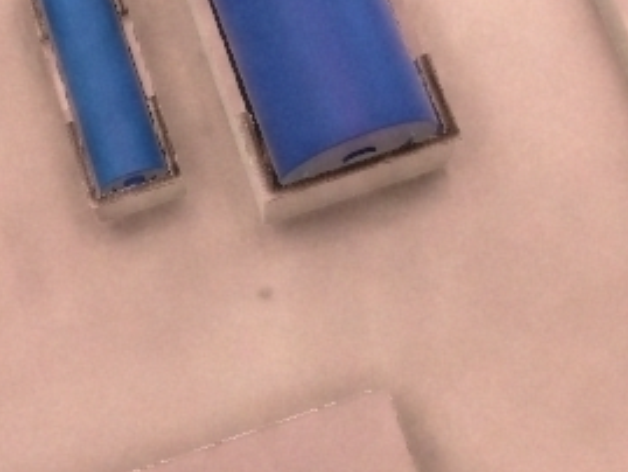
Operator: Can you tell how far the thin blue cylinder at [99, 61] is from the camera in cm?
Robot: around 22.7 centimeters
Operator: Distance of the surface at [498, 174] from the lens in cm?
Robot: around 24.0 centimeters
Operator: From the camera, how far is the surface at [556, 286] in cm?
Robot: around 23.6 centimeters
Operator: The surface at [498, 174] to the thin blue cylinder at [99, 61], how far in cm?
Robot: around 8.5 centimeters
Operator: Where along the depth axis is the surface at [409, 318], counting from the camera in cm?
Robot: around 23.4 centimeters
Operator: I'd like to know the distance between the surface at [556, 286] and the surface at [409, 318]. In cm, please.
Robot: around 3.1 centimeters
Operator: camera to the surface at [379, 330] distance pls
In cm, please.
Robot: around 23.3 centimeters
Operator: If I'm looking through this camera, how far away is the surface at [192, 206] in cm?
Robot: around 23.6 centimeters
